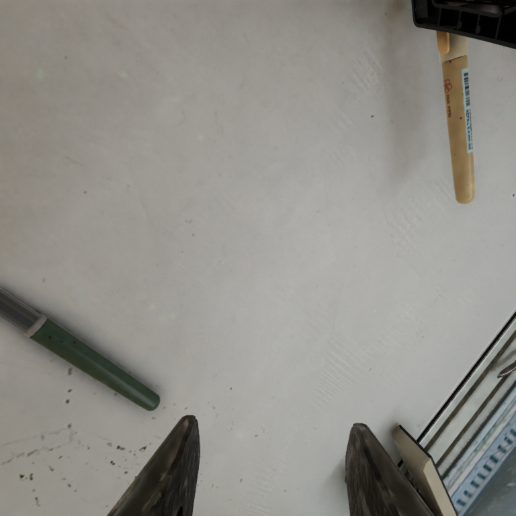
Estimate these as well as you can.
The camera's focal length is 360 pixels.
**If the jaws kept going straight ahead, would they pass within 50 millimetres of the green pen at column 109, row 374?**
Nope.

**to reach the beige pen at column 457, row 118 the gripper should move how much each direction in its frame
Tell me briefly.**
About 99 millimetres right, 63 millimetres up and 152 millimetres forward.

**What vertical offset, in the gripper frame, lies between pixel column 95, row 195 and the gripper's approach axis? Tell me briefly.**
31 millimetres up in the tool frame.

**Need to know: does aligning with pixel column 438, row 207 require a leftward move of the jaws?**
Nope.

**What forward distance along the gripper's pointing direction separates the fingertips from the green pen at column 109, row 374? Tell me briefly.**
Close to 74 millimetres.

**What distance along the pointing axis separates the jaws from pixel column 95, row 195? Tell me briefly.**
Approximately 105 millimetres.

**How far must I translate sideways so my jaws align with pixel column 95, row 195? Tell me briefly.**
89 millimetres left or so.

**What's the approach-axis offset to pixel column 438, row 207 from the fingertips? Tell me briefly.**
About 189 millimetres, forward only.

